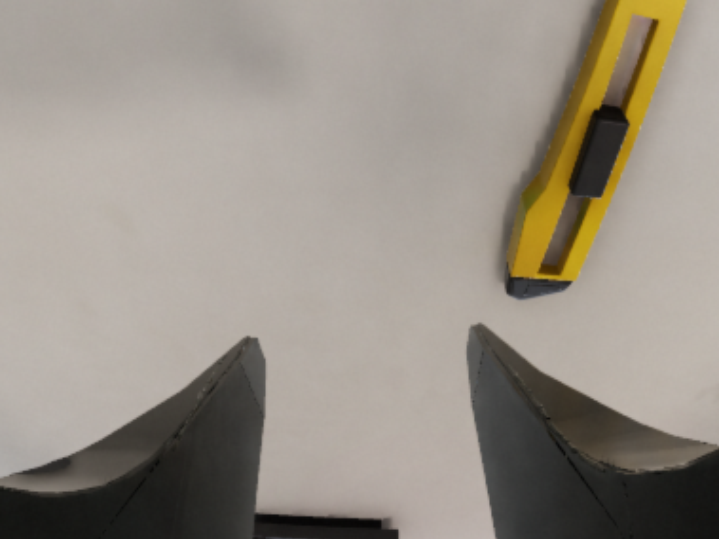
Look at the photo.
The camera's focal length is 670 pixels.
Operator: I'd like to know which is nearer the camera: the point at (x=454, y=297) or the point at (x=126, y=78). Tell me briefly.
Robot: The nearer one is the point at (x=126, y=78).
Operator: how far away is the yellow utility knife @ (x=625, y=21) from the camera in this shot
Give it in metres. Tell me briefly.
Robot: 0.190 m, roughly.
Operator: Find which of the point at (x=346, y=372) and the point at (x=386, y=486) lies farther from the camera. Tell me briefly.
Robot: The farther one is the point at (x=386, y=486).
